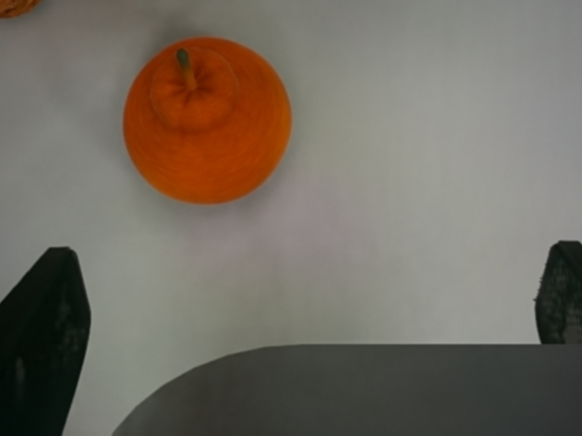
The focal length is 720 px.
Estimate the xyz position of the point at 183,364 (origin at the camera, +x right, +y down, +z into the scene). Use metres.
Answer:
(-0.056, 0.077, 0.380)

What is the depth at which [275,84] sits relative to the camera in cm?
35.6

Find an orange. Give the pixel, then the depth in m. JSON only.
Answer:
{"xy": [234, 110], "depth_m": 0.335}

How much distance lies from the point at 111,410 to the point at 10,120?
0.549 ft

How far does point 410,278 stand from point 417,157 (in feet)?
0.220

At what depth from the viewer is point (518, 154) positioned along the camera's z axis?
40.1 centimetres

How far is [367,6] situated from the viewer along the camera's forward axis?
414 mm

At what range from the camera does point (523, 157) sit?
1.314ft

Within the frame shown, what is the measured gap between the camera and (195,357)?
38.1 centimetres

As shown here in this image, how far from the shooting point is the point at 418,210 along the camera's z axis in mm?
395

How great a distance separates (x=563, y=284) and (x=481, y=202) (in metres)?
0.259

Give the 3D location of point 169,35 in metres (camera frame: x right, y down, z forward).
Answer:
(-0.069, -0.103, 0.410)

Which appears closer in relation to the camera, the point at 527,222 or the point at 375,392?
the point at 375,392

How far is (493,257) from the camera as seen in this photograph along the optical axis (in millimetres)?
391

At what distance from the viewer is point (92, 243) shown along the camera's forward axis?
1.278 ft

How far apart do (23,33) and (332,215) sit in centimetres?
20.2

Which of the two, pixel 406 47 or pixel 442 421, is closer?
pixel 442 421

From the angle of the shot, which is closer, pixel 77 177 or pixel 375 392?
pixel 375 392
